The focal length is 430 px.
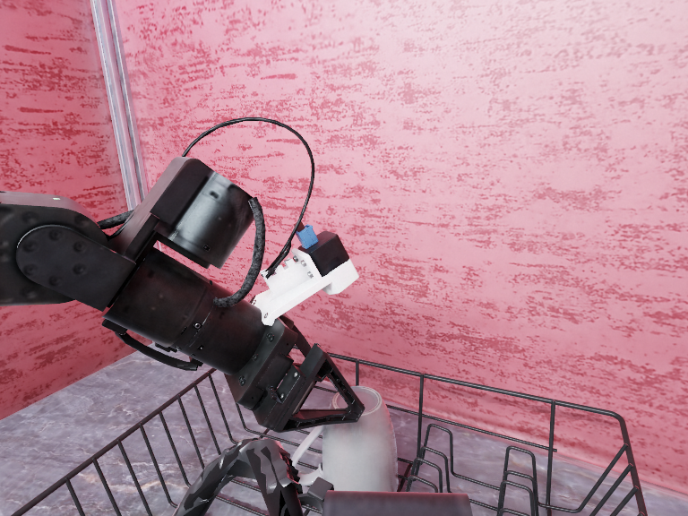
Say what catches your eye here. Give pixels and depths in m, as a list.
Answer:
- black dish rack [624,434]: 0.403 m

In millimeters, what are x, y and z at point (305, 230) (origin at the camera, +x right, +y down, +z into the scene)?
(-32, -22, 353)

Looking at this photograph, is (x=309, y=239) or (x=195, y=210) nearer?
(x=195, y=210)

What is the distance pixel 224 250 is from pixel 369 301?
0.355 metres

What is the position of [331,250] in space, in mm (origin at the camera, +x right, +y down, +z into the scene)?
(-10, -6, 357)

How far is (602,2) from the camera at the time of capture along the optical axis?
40.1 cm

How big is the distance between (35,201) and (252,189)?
17.60 inches

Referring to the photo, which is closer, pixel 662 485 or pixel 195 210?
pixel 195 210

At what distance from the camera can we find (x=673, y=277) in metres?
0.436

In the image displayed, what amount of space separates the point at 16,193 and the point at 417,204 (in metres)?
0.412

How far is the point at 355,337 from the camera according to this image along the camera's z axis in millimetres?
677

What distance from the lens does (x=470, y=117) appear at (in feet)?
1.604

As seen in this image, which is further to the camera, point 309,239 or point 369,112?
point 369,112

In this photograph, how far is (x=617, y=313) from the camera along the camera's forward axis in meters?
0.472

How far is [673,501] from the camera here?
46.6cm

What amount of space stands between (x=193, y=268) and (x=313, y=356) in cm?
58.9

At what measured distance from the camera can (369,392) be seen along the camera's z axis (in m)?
0.454

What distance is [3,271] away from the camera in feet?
0.785
